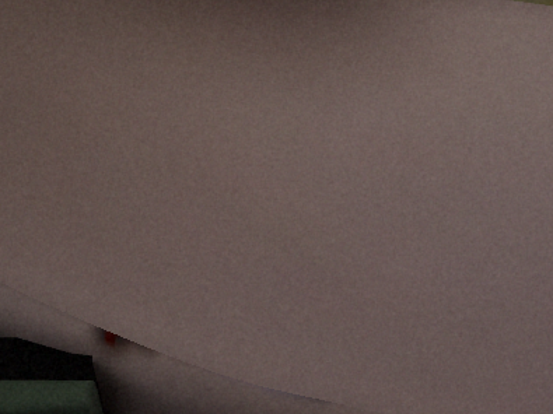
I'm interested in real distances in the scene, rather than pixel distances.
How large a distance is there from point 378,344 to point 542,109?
2.03 inches

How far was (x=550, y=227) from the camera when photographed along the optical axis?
557 millimetres

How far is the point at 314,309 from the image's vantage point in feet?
1.77

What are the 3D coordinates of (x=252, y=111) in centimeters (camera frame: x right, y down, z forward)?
(-0.3, -1.3, 56.5)

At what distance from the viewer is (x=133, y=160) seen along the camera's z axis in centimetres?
55.6

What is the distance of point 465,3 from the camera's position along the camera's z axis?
584 mm

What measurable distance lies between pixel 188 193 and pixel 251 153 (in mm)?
12

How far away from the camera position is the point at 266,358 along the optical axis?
1.753 ft

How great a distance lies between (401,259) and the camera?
1.801 feet

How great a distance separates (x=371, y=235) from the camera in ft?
1.81

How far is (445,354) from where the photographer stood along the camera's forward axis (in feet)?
1.77

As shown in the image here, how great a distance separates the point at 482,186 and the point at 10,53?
0.07m

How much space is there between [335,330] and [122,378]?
0.03m

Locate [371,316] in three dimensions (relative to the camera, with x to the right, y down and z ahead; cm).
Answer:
(1.3, 1.5, 54.1)

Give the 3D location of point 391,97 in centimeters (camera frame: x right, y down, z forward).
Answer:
(1.6, -1.5, 57.0)

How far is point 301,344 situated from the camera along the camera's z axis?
537mm

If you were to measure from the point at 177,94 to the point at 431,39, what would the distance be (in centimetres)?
3.9
